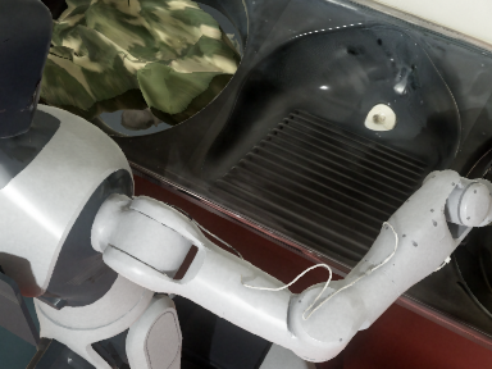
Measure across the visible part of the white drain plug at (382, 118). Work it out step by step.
Actual size ≈ 6.3 cm
Endpoints: (369, 113), (397, 124)
Size in pixels = sqrt((397 - 369)^2 + (124 - 113)^2) = 30 px
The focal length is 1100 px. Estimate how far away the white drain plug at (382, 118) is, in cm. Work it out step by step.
Distance = focal length * actual size / size in pixels = 1100 * 6.3 / 30 = 231.0 cm
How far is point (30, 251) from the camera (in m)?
1.653
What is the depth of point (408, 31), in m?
2.118
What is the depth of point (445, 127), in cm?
211.7
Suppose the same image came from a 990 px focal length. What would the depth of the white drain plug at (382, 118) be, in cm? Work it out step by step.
Distance = focal length * actual size / size in pixels = 990 * 6.3 / 30 = 207.9 cm
